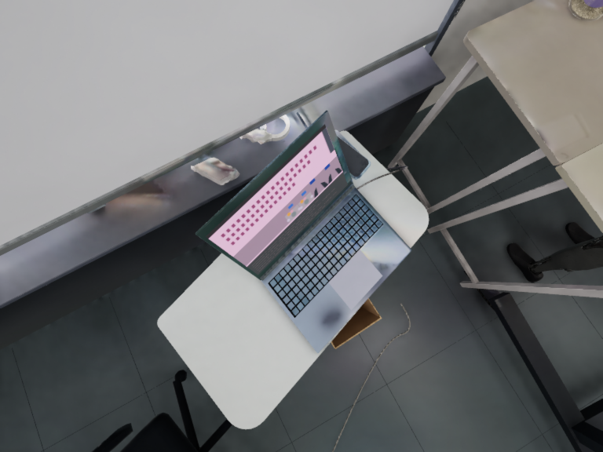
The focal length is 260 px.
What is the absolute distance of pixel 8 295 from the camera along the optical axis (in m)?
0.81

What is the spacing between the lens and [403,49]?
0.87 meters

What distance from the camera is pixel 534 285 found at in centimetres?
87.6

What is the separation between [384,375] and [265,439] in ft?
2.00

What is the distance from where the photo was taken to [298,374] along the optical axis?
25.54 inches

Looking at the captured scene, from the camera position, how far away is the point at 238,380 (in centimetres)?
64.8

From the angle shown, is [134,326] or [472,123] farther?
[472,123]

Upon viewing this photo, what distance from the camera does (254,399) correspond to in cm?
63.9

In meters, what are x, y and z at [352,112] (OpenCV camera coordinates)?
(0.179, -0.400, 0.918)

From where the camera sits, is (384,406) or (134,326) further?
(134,326)

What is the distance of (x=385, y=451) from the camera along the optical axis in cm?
115.4

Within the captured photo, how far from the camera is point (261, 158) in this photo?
2.917 ft

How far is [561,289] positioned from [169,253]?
1462mm

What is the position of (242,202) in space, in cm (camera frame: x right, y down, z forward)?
(-11.7, -4.6, 51.4)

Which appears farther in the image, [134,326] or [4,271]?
[134,326]

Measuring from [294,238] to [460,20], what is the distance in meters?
0.93

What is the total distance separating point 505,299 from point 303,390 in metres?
0.99
